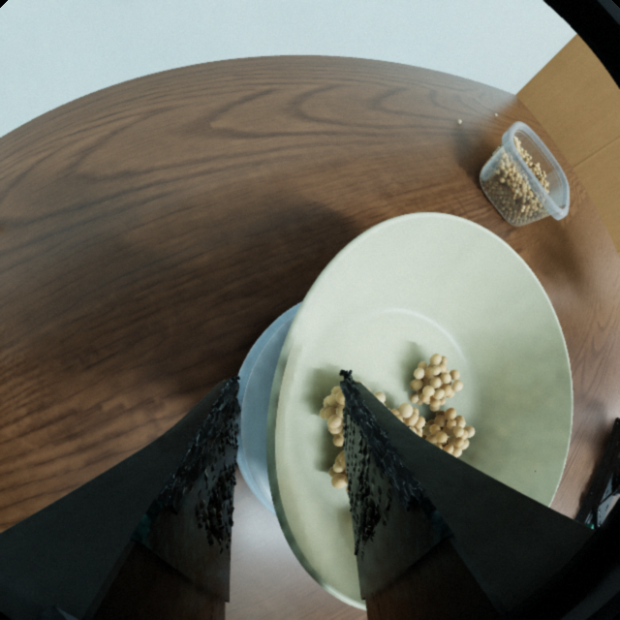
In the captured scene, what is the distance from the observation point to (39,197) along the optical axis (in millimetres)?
147

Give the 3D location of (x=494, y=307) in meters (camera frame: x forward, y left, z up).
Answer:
(0.149, -0.106, 0.001)

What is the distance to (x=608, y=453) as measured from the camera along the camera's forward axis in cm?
28.5

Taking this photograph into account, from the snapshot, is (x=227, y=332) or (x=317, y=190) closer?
(x=227, y=332)

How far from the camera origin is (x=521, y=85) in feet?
1.67

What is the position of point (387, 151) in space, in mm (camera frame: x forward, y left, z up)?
(259, -77, 156)

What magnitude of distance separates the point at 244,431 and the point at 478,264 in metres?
0.14

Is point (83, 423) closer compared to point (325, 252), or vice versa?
point (83, 423)

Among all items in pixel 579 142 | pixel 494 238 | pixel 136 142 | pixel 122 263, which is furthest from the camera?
pixel 579 142

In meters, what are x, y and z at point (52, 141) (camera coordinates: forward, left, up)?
(0.158, 0.220, 0.144)

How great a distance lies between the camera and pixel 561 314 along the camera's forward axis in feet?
0.99

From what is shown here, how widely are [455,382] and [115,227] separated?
226 mm

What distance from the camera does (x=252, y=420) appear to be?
13.0 cm

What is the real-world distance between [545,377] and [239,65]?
1.256ft

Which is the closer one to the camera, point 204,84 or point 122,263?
point 122,263

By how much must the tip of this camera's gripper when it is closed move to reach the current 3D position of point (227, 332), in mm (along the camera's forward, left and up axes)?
(85, 43, 13)

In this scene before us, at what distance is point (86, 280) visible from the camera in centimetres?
15.1

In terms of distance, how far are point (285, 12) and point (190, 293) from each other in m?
0.31

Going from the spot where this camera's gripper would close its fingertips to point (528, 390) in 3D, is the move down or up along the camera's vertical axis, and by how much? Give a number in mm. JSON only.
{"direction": "down", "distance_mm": 22}

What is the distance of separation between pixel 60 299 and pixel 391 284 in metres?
0.20

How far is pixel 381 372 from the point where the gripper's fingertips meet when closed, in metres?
0.08

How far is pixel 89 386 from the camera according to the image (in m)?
0.14

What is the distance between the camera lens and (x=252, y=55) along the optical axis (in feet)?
0.81

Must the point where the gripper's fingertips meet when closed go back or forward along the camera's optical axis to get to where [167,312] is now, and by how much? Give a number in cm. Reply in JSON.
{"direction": "forward", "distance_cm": 7.6}

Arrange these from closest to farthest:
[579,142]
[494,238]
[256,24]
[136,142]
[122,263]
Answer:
1. [494,238]
2. [122,263]
3. [136,142]
4. [256,24]
5. [579,142]

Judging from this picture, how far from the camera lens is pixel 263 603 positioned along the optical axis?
0.424ft

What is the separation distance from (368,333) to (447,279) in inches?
2.06
